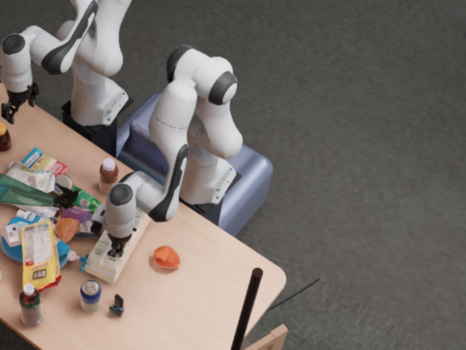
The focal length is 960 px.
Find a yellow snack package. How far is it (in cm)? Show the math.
Pixel: (41, 262)
Edges: (32, 223), (43, 288)
Size in pixels = sqrt((43 - 32)^2 + (288 - 223)^2) = 66 px
Actual size: about 20.7 cm
Depth = focal length * actual size / size in pixels = 960 * 20.7 / 66 = 301.1 cm
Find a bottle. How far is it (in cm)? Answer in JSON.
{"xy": [32, 315], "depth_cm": 291.9}
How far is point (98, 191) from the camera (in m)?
3.293
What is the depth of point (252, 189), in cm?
378.7
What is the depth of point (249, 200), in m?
3.794
